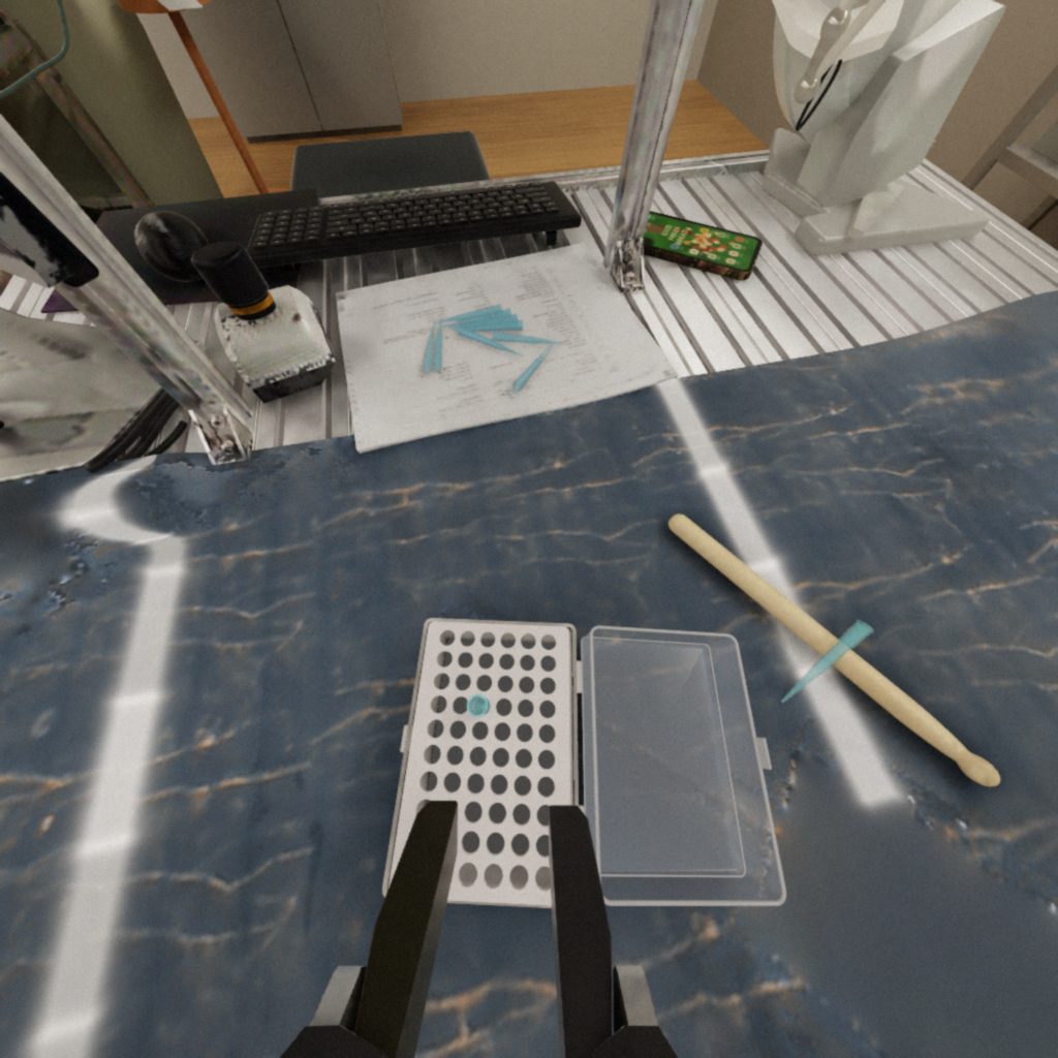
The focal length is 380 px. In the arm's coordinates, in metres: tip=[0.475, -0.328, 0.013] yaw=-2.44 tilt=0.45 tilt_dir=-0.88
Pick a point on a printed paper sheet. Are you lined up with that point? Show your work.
Printed paper sheet: at (408, 308)
Spot straight below the gripper: (511, 786)
Gap right in the picture ≈ -0.120 m
Gap up in the picture ≈ 0.413 m
Picture right, in the arm's axes = (cos(yaw), sin(yaw)) = (cos(-2.44), sin(-2.44)) = (-0.764, -0.645)
Picture up, in the arm's axes = (-sin(yaw), cos(yaw)) = (0.645, -0.764)
Move = gap right × picture right + gap up × picture up = -0.120 × (-0.764, -0.645) + 0.413 × (0.645, -0.764) = (0.358, -0.238) m
New position = tip + move = (0.475, -0.328) + (0.358, -0.238) = (0.833, -0.566) m
Distance to move = √(0.358² + (-0.238)²) = 0.430 m
Lined up (within 0.02 m)? 0.430 ≥ 0.02, so no
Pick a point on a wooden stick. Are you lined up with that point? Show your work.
Wooden stick: at (874, 687)
Spot straight below the gripper: (511, 786)
Gap right in the picture ≈ 0.217 m
Gap up in the picture ≈ 0.043 m
Picture right, in the arm's axes = (cos(yaw), sin(yaw)) = (cos(-2.44), sin(-2.44)) = (-0.764, -0.645)
Picture up, in the arm's axes = (-sin(yaw), cos(yaw)) = (0.645, -0.764)
Move = gap right × picture right + gap up × picture up = 0.217 × (-0.764, -0.645) + 0.043 × (0.645, -0.764) = (-0.138, -0.173) m
New position = tip + move = (0.475, -0.328) + (-0.138, -0.173) = (0.337, -0.501) m
Distance to move = √((-0.138)² + (-0.173)²) = 0.221 m
Lined up (within 0.02 m)? 0.221 ≥ 0.02, so no
